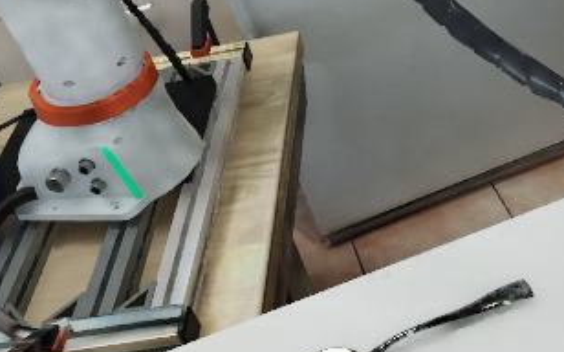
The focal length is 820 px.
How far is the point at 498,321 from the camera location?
0.501 m

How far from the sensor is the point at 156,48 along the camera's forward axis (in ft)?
5.735

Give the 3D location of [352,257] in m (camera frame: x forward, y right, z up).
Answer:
(1.832, 0.160, -0.181)

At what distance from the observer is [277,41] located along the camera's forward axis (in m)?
1.207

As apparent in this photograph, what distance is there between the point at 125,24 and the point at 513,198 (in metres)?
1.170

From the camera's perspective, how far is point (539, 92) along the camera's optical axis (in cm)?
31.5

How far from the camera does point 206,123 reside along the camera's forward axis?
1.058 meters

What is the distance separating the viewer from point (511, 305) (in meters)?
0.507

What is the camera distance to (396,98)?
166.0cm

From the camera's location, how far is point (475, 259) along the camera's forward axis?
21.36 inches

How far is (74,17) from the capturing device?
0.815 meters

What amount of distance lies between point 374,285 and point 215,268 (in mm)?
377

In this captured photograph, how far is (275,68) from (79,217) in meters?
0.350

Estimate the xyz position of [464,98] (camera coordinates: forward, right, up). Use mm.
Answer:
(1694, 385, 164)

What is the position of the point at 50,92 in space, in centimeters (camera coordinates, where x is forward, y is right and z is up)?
(89.3, -23.7, 8.8)
